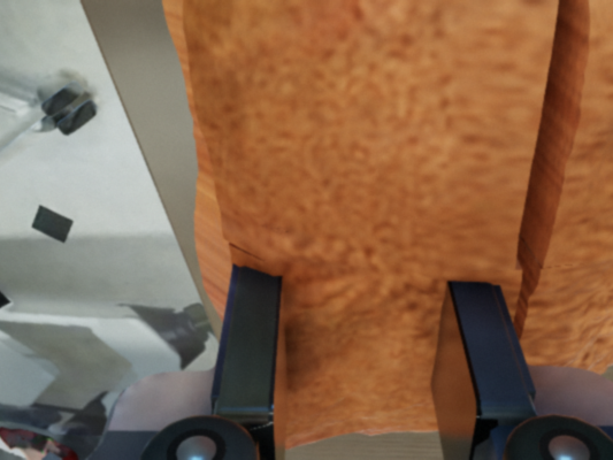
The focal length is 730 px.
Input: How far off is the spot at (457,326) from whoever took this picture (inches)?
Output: approximately 3.6 in
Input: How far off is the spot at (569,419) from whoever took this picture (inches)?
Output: approximately 3.0 in
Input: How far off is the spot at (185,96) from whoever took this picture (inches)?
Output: approximately 7.7 in
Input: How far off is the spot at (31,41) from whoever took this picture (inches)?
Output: approximately 39.4 in
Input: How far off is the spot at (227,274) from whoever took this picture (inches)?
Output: approximately 5.7 in
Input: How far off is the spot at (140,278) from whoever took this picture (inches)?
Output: approximately 47.2 in
